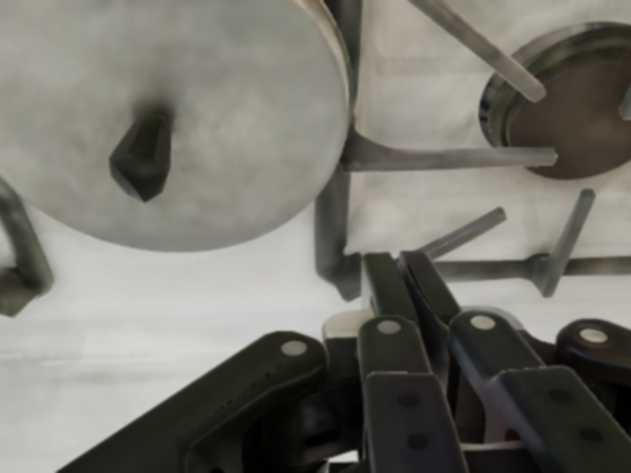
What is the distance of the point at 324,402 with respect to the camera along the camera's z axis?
12.0cm

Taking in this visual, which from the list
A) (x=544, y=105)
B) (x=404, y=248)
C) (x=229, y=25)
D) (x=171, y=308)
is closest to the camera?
(x=229, y=25)

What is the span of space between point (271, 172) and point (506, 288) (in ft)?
0.646

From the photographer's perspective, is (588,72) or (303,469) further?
(588,72)

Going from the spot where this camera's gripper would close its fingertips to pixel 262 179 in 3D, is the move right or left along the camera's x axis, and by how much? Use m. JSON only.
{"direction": "left", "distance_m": 0.042}

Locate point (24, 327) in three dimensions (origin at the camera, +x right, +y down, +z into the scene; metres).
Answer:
(-0.179, 0.056, 0.424)

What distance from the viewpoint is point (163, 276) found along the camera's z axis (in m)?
0.398

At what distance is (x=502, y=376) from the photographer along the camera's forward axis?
10.6 centimetres

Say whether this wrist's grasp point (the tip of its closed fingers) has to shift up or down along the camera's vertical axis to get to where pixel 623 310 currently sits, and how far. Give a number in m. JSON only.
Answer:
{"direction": "down", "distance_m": 0.034}

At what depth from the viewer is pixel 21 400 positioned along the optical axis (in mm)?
410

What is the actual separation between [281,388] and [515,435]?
37 millimetres

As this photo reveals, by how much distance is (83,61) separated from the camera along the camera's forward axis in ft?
0.834

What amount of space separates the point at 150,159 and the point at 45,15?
6.3 cm

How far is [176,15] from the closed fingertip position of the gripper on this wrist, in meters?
0.133

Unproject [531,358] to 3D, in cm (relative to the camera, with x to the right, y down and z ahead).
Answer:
(3.6, 2.0, 11.7)

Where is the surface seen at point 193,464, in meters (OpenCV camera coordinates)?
(-0.017, 0.032, 0.098)

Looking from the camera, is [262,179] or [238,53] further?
[262,179]

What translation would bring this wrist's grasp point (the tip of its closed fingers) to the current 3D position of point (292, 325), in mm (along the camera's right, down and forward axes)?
(-34, 42, 256)

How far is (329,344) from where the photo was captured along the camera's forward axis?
133 millimetres

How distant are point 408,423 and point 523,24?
248 millimetres

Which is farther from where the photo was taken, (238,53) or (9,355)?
(9,355)

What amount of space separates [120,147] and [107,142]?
1.39 inches

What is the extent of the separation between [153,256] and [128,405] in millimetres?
94

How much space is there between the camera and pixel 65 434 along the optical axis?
1.308 feet

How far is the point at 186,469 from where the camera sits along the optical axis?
93 mm

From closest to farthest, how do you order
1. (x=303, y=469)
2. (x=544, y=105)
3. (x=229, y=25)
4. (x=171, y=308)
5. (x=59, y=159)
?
(x=303, y=469) < (x=229, y=25) < (x=59, y=159) < (x=544, y=105) < (x=171, y=308)

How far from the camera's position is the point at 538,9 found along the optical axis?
0.965 ft
